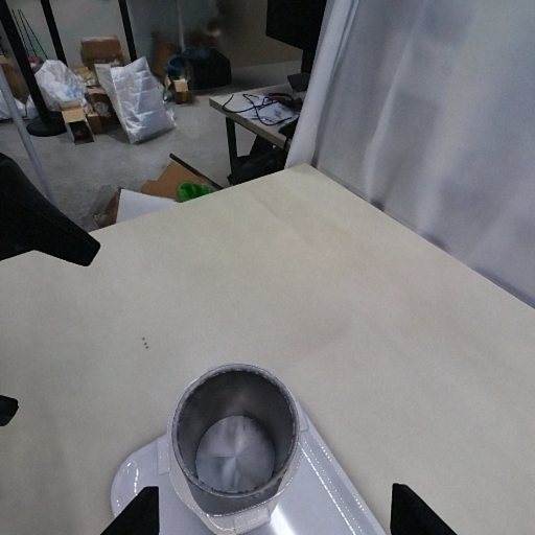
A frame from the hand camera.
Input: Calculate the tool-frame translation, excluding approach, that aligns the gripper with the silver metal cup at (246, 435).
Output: Left by 1.9 centimetres and down by 3.8 centimetres.
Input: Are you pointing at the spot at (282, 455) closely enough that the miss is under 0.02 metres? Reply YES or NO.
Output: NO.
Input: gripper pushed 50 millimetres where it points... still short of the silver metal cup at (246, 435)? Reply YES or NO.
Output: YES.
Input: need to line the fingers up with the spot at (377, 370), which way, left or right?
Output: Right.
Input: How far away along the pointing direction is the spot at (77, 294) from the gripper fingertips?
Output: 33.5 centimetres.
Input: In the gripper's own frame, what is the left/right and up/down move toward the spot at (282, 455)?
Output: Right by 0.6 centimetres and down by 3.1 centimetres.
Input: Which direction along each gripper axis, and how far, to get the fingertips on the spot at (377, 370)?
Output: Right by 13.6 centimetres, down by 6.3 centimetres and forward by 26.8 centimetres.
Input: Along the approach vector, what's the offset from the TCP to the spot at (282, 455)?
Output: 7.2 centimetres.
